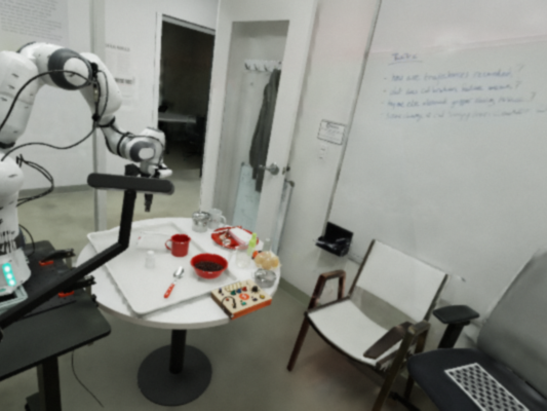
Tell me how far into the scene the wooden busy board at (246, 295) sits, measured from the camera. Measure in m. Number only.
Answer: 1.25
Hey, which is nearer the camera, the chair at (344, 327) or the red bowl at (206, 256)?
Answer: red bowl
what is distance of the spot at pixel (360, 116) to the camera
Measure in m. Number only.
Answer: 1.99
